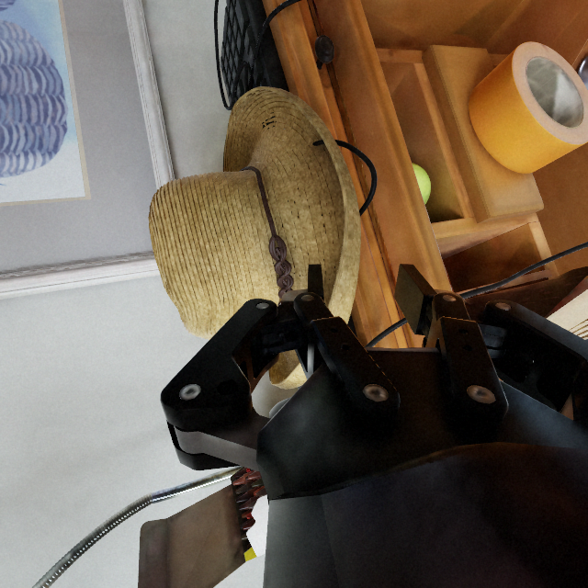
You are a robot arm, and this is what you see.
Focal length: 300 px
Input: Find the distance between the orange tape roll seen at (525, 136) and the camera.
Output: around 29.4 cm
Input: Could you estimate how much farther the black desk lamp seen at (121, 516) is from the camera than the black power cord seen at (555, 256)?
Output: around 6.9 cm
Input: Is pixel (469, 389) further back in the scene than pixel (562, 396)?
Output: no
Input: Who's closer to the camera, pixel (285, 196) or pixel (548, 580)?
Output: pixel (548, 580)
Input: Need to know if pixel (226, 392) is further from the camera than pixel (449, 88).
Output: no
Input: From pixel (226, 392), how far is the black desk lamp seen at (121, 516)?
Output: around 32.3 cm
Input: What's the z-distance of pixel (313, 190) from the camera?
Output: around 23.1 cm
